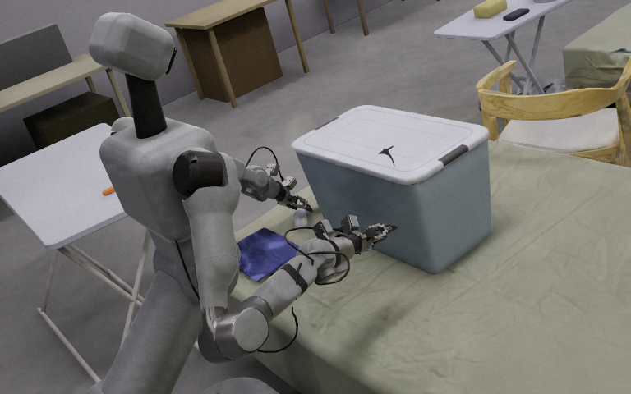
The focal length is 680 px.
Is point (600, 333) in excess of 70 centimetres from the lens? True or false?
true
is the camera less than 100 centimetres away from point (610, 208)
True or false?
false
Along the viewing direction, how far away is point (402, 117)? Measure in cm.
The distance between the camera and point (402, 117) comes out to 223 centimetres.
